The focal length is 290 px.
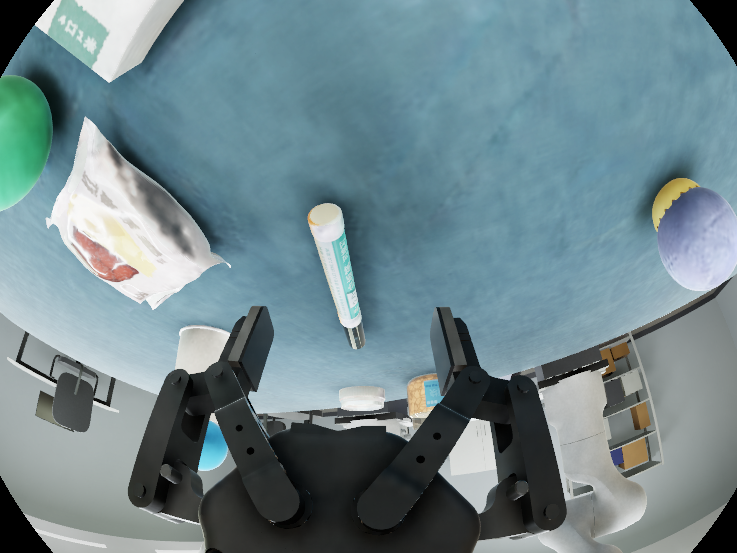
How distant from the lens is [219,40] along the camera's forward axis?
0.066m

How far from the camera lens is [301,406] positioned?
544 millimetres

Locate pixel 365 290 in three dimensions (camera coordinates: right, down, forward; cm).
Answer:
(-0.2, 0.9, 19.4)

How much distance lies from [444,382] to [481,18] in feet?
0.451

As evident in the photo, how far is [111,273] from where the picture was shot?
0.392 feet

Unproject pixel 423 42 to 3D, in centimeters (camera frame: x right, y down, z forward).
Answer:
(1.8, -7.8, 7.4)

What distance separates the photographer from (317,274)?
0.583 ft

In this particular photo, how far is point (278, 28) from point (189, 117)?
5.0 centimetres

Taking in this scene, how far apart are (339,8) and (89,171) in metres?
0.116

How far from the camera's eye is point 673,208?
0.096 meters

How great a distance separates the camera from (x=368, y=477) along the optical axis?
0.069 meters

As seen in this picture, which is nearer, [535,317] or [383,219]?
[383,219]

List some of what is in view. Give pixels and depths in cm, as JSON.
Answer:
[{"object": "white snack packet", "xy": [128, 204], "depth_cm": 9.2}, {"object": "yellow stand", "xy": [674, 186], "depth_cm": 9.7}, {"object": "purple ball", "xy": [698, 236], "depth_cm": 7.9}]

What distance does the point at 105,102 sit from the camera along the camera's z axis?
7.1 cm

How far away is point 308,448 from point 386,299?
0.447 ft

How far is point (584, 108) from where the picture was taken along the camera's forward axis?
0.280 feet

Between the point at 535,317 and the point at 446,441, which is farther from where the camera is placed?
the point at 535,317

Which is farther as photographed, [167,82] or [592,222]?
[592,222]
